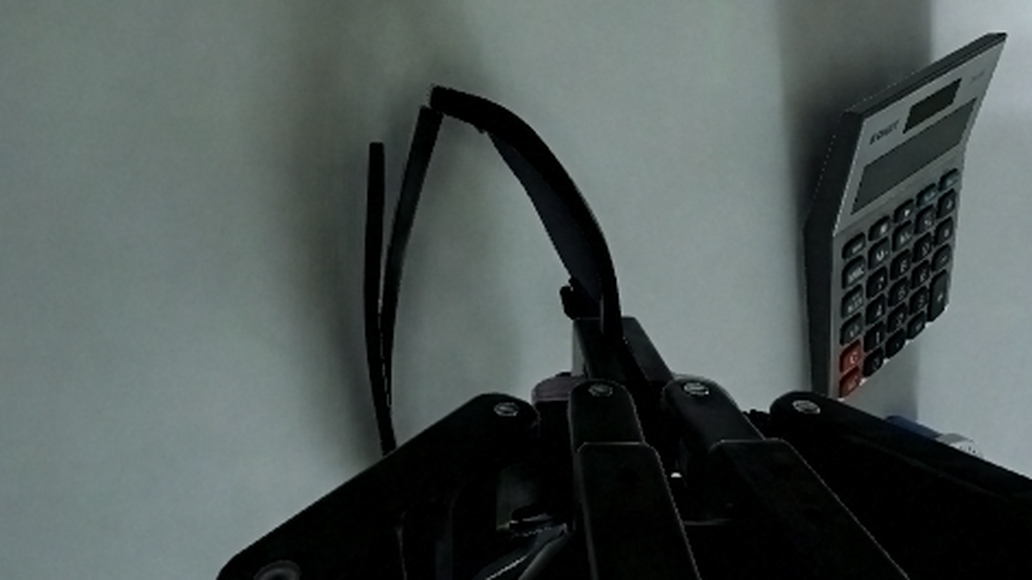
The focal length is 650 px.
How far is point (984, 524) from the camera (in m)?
0.094
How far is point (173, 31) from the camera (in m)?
0.130
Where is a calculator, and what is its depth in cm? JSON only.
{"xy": [897, 180], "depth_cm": 25.9}
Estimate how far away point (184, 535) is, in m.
0.151
